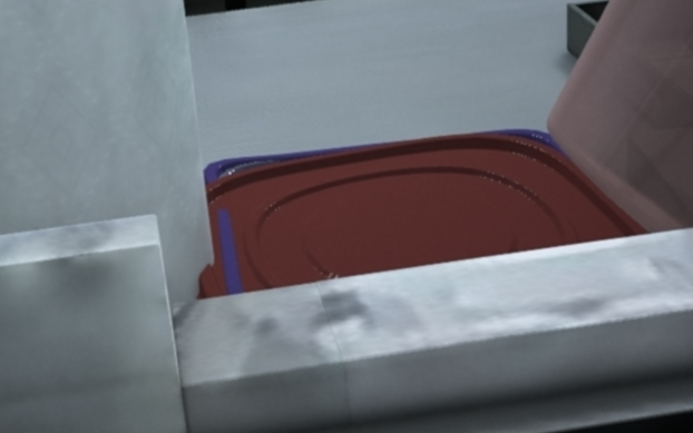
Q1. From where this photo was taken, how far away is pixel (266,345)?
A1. around 37.4cm

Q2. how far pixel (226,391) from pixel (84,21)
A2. around 13.0cm

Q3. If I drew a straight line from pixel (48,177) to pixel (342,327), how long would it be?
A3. around 11.4cm

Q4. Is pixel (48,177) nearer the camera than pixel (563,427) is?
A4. no

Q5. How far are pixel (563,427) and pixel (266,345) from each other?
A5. around 8.6cm

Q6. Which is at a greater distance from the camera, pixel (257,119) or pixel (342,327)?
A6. pixel (257,119)

